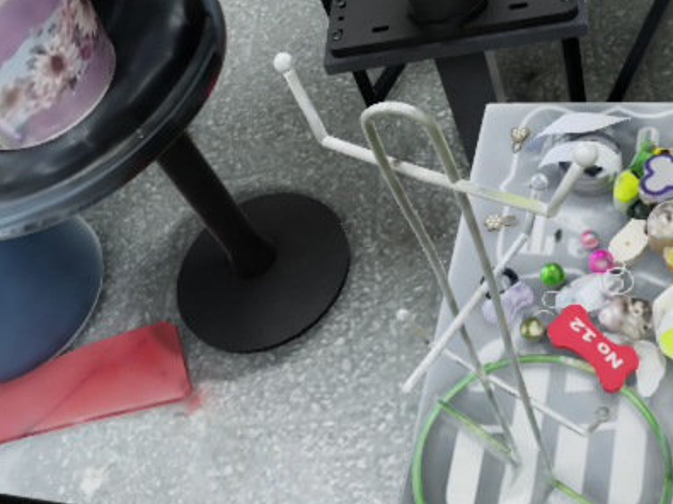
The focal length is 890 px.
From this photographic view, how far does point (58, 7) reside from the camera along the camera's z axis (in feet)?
2.05

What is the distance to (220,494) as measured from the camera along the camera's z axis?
976 millimetres

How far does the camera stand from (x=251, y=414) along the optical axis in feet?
3.34

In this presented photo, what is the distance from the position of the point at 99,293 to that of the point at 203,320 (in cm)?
18.1

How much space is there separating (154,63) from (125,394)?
49.3cm

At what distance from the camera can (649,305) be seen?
511mm

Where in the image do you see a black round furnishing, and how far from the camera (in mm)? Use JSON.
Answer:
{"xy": [172, 31], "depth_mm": 732}

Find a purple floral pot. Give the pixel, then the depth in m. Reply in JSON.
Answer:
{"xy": [17, 65], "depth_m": 0.623}

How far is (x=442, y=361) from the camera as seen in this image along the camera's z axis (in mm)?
546

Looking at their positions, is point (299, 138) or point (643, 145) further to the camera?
point (299, 138)

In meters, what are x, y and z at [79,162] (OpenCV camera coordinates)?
(-0.197, -0.069, 0.696)

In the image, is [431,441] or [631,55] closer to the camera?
[431,441]

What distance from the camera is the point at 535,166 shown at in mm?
601

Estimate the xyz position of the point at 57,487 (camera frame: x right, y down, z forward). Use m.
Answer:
(-0.319, 0.271, 1.050)

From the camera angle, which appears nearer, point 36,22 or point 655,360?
point 655,360

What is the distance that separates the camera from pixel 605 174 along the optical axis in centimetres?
55.4

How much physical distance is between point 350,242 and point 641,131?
554mm

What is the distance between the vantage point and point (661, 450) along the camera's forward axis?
0.47 m

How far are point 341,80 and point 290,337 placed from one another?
0.41 meters
